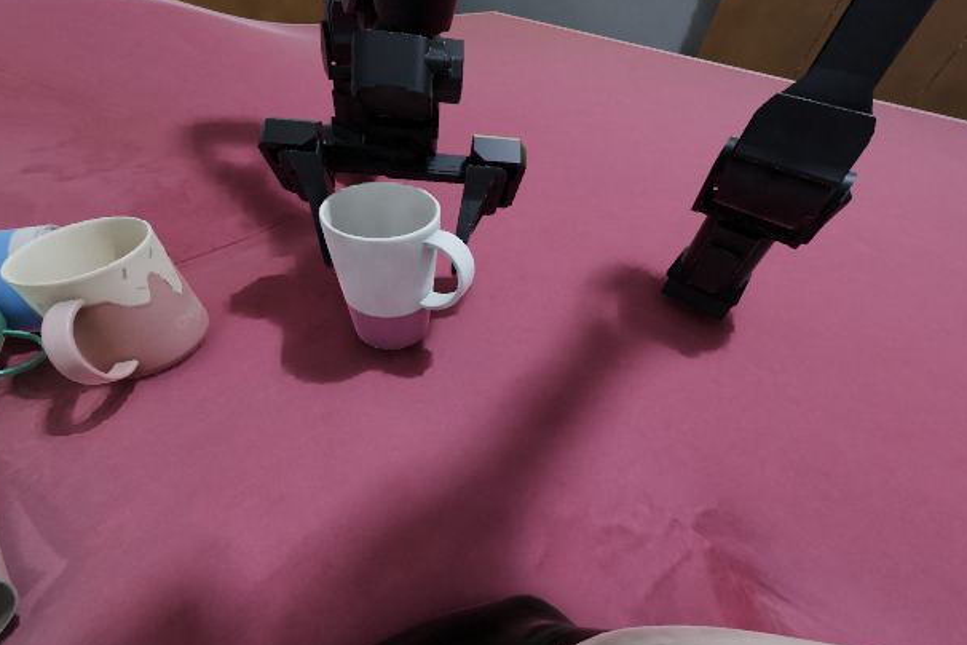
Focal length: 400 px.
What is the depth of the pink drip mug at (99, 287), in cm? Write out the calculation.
Actual span: about 11.7 cm
Opposite edges: (64, 226), (149, 373)
Span in pixels = sqrt((149 - 64)^2 + (373 - 226)^2) = 170 px
Distance = focal length * actual span / span in pixels = 400 * 11.7 / 170 = 27.5 cm
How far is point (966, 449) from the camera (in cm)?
30.0
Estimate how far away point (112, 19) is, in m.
0.642
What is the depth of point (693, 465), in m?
0.267
